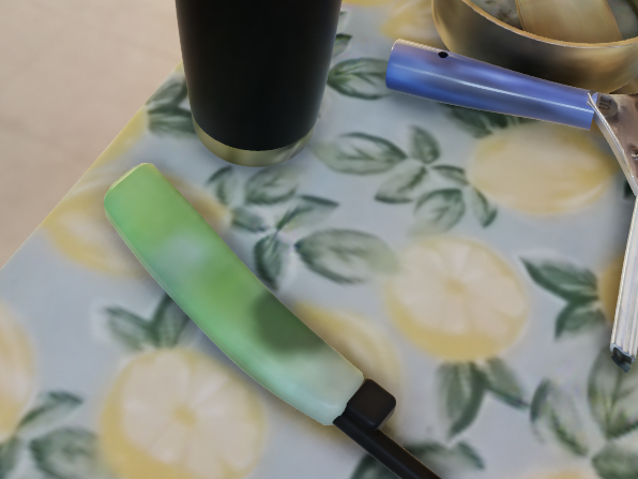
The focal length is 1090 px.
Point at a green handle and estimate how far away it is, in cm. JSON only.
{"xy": [234, 317], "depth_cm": 52.3}
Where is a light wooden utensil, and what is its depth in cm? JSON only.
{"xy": [550, 5], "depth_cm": 68.9}
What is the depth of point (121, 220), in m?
0.55
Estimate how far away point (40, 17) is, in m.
1.71
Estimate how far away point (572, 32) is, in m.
0.69
